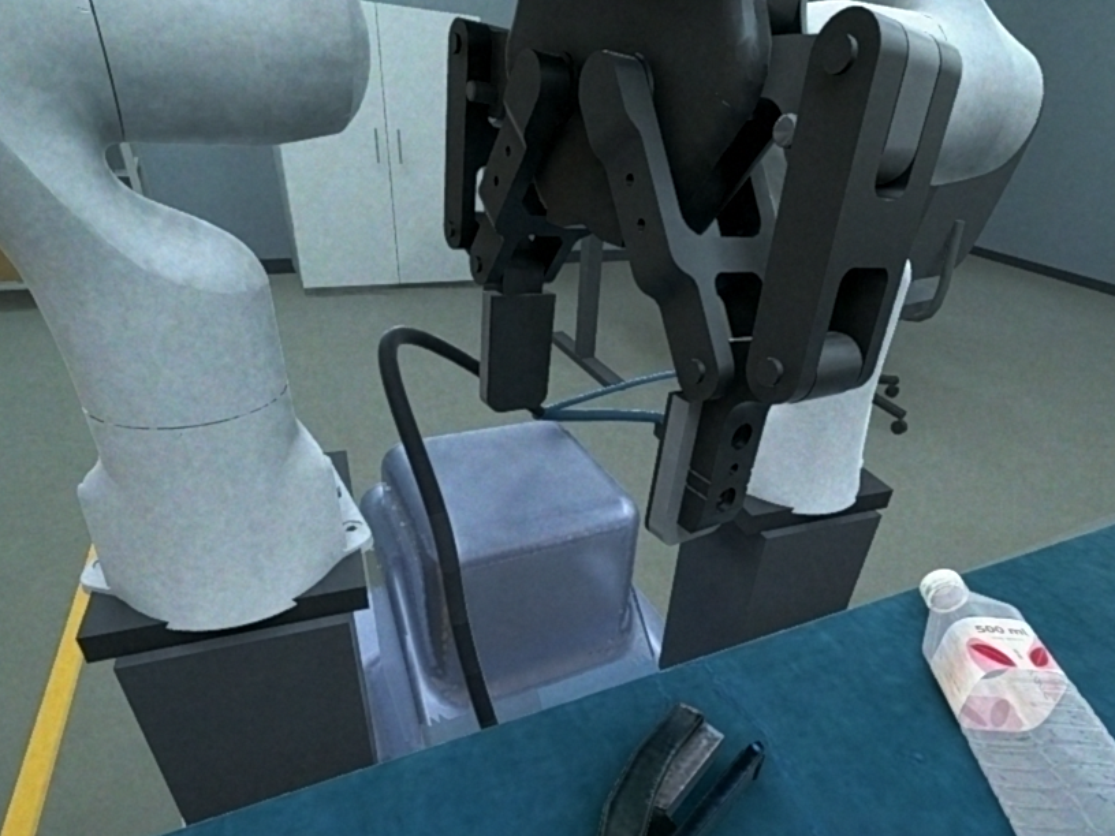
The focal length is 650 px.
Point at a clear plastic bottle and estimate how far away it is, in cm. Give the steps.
Pixel: (1035, 730)
Opposite edges: (985, 776), (1087, 702)
Span in the image = √((1087 - 985)² + (776 - 702)²) = 126 px
Physical span ≈ 7.3 cm
Depth = focal length · physical span / span in the image = 650 · 7.3 / 126 = 37.7 cm
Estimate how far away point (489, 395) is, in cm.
20.5
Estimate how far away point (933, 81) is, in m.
0.10
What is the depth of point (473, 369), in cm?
54.4
